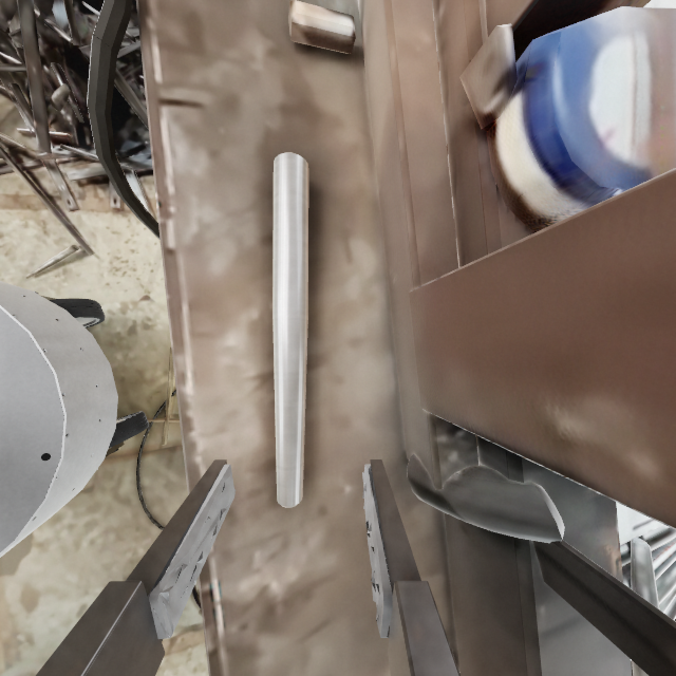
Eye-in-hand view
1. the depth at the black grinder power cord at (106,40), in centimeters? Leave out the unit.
9.8
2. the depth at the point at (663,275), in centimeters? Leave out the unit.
3.3
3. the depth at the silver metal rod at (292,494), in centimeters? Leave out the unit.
10.4
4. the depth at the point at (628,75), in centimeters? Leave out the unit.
6.6
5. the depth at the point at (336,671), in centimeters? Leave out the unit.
12.2
